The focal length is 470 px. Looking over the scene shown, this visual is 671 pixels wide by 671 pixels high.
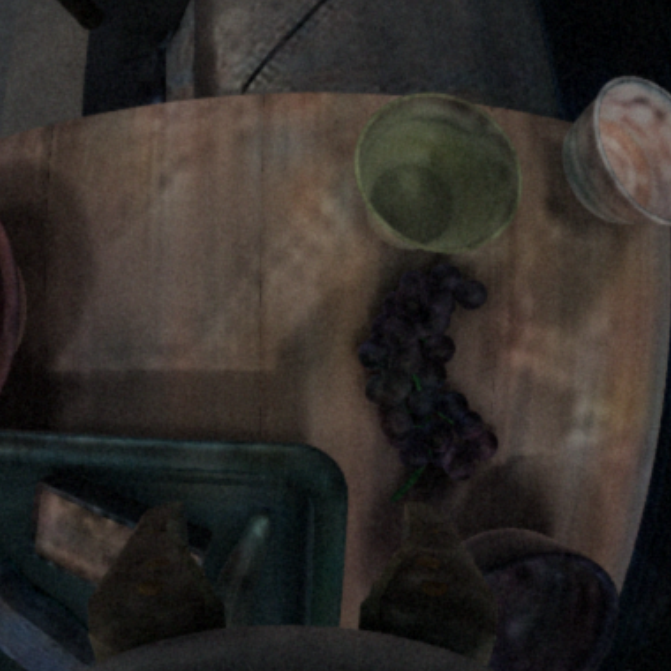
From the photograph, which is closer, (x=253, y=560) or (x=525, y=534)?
(x=525, y=534)

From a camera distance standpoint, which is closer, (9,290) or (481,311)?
(9,290)

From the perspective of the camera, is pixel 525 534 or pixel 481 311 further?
pixel 481 311

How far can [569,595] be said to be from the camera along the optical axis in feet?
0.868

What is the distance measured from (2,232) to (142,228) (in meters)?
0.091

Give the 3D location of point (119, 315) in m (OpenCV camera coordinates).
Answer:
(-0.139, -0.017, 0.286)

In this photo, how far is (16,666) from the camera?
28.9 centimetres

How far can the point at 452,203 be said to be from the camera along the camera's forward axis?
10.80 inches

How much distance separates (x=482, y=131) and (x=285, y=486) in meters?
0.236

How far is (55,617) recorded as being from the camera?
0.269m

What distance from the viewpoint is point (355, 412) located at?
0.292 m

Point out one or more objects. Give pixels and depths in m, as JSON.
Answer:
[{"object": "blue grey sponge", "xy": [53, 640], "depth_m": 0.252}, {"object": "white cup", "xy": [648, 177], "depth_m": 0.283}, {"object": "light green cup", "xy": [454, 191], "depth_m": 0.268}]

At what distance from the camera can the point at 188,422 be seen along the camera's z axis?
11.41 inches

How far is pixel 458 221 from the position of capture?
26.2 cm

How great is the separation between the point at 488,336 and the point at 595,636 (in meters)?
0.211

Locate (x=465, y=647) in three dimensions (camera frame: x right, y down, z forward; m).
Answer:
(0.030, 0.066, 0.085)

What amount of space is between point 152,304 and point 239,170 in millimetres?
101

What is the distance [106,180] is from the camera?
0.282m
